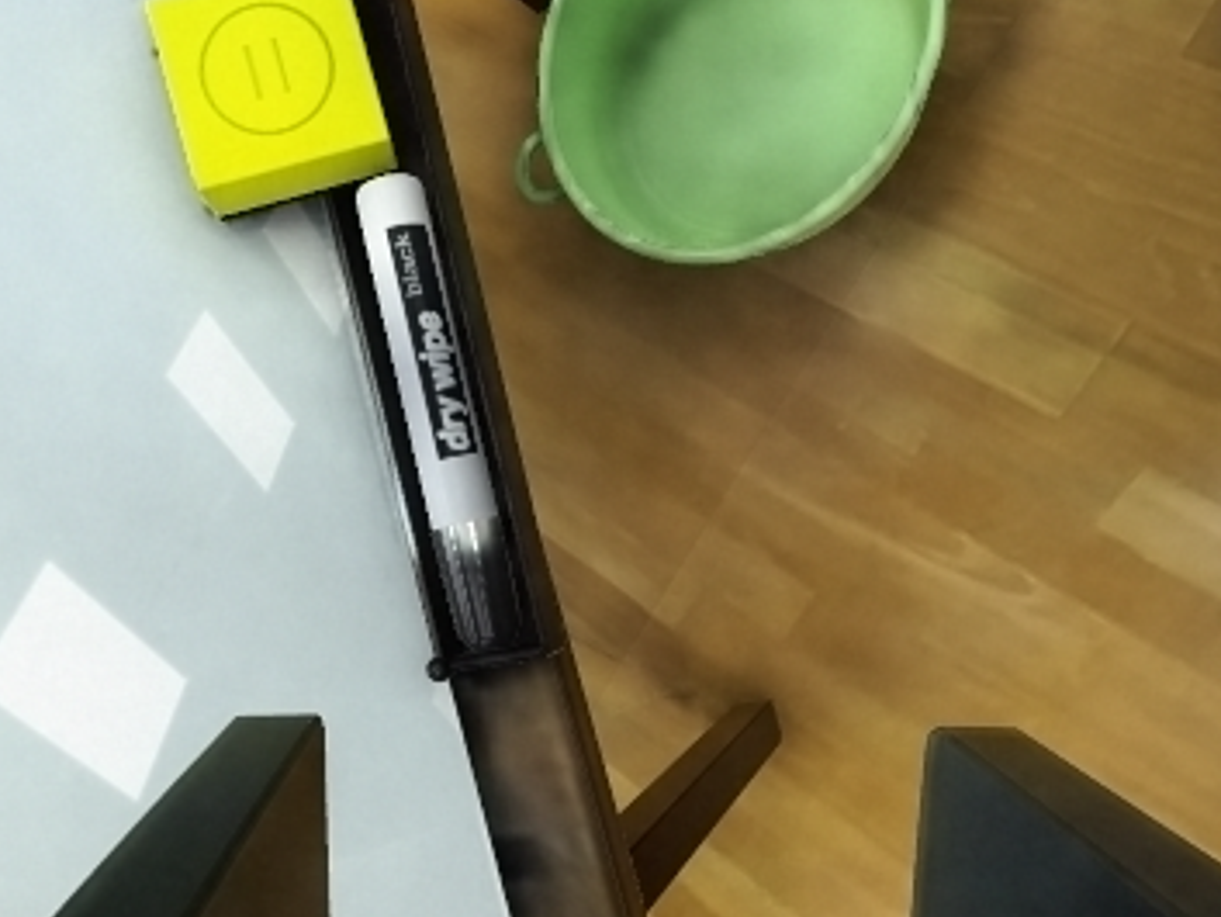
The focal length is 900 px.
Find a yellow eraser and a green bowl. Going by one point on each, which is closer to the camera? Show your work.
Yellow eraser: pixel (250, 50), depth ≈ 22.1 cm
Green bowl: pixel (748, 15), depth ≈ 37.9 cm
Comparison: 22.1 < 37.9
Closer to the camera: yellow eraser
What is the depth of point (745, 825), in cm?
42.8
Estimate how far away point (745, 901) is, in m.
0.43
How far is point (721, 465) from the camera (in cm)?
41.2
